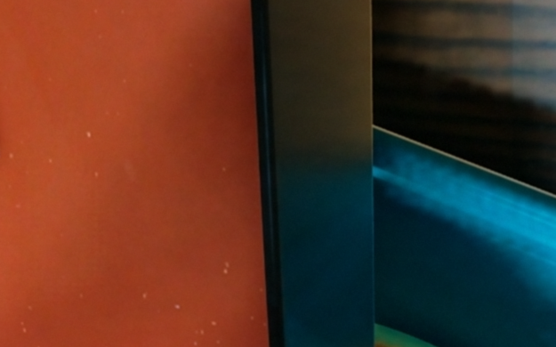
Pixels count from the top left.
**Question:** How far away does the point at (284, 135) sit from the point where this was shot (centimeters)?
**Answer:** Approx. 7.2 centimeters

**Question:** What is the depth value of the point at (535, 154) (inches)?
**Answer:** Approx. 6.2 inches

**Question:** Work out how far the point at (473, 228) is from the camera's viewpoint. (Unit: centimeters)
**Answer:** Approx. 16.4 centimeters

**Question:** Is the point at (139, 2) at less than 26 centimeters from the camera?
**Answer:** Yes

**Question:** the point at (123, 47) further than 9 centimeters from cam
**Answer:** Yes

